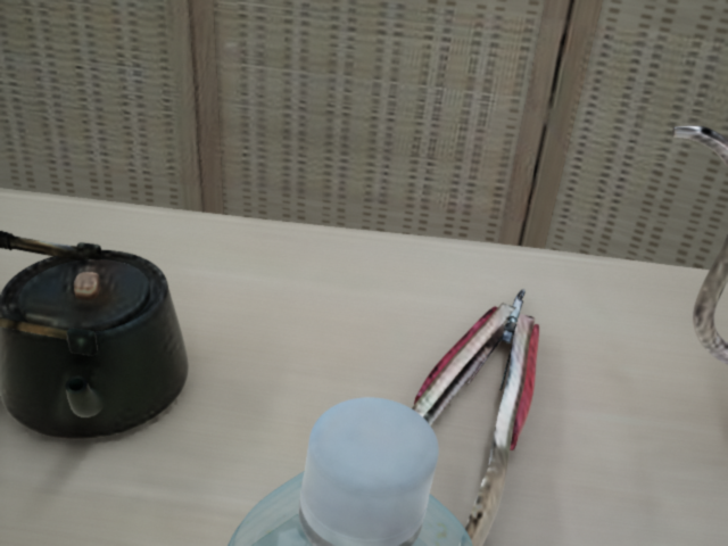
- What's the camera's distance to the silver kettle at (704, 337) in cm?
- 36 centimetres.
- Tell me if pixel (711, 274) is farther away than pixel (295, 46). True or false?
- False.
- What is the distance between the camera and pixel (118, 304) in cm?
- 37 centimetres.
